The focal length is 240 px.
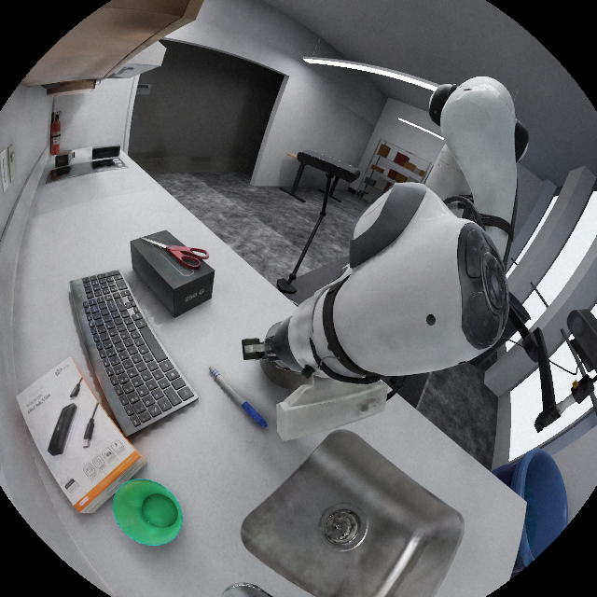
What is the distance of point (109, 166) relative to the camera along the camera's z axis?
93.3 centimetres

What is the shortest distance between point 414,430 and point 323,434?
0.21 m

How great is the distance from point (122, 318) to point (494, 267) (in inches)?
20.30

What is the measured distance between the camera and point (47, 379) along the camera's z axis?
0.20 meters

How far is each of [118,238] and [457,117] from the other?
792mm

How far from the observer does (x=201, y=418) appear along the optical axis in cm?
31.5

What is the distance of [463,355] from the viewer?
0.345ft

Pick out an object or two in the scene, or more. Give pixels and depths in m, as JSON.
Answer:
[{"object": "green cup", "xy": [159, 522], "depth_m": 0.174}, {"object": "black keyboard", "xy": [151, 375], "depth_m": 0.318}, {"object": "red scissors", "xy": [172, 250], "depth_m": 0.450}, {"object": "sink strainer", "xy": [336, 533], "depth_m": 0.345}]

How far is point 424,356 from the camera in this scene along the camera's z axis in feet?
0.38

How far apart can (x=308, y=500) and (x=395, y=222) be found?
1.697 ft

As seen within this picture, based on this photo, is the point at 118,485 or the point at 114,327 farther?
the point at 114,327

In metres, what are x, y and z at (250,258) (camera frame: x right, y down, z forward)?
(-0.453, -0.374, 2.239)

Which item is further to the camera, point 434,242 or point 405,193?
point 405,193

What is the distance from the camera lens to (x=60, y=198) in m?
0.59

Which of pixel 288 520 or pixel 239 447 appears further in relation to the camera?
pixel 288 520

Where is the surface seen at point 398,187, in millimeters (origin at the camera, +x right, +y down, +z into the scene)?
(83, -91, 174)

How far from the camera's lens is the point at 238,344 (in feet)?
1.45

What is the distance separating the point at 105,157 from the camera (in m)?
1.05
